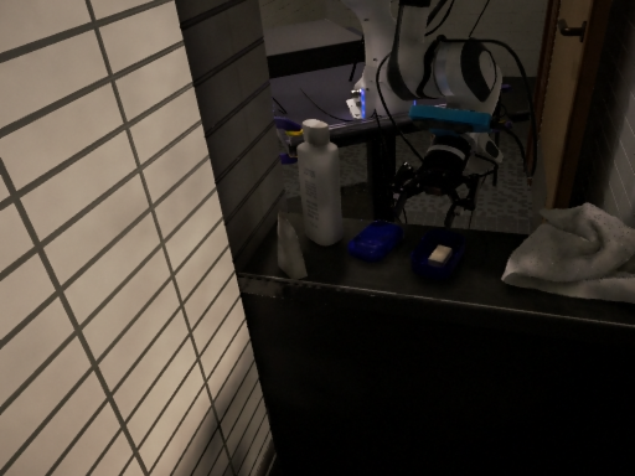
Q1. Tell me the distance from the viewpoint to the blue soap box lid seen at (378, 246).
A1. 89.1 centimeters

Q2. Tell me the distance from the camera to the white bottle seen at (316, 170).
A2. 85.0 centimeters

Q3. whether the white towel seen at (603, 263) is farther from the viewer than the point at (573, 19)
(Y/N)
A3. N

